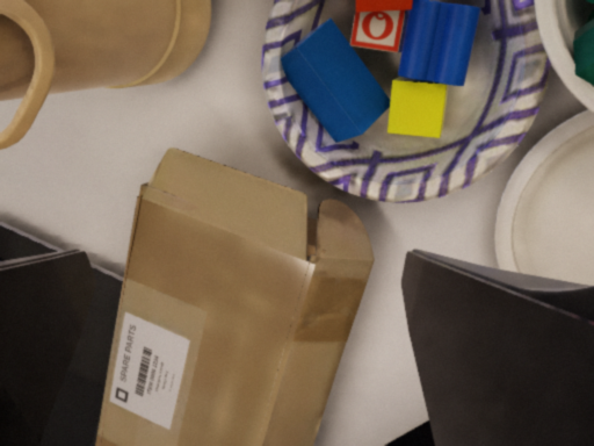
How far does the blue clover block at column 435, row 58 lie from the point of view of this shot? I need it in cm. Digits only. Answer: 31.4
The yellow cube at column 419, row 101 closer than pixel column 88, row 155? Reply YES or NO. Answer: YES
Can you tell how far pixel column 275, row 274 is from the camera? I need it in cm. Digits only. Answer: 36.1
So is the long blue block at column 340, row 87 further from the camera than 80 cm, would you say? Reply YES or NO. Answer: NO
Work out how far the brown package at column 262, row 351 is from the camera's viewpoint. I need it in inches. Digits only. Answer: 14.9
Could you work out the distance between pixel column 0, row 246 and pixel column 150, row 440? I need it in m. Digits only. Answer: 0.187
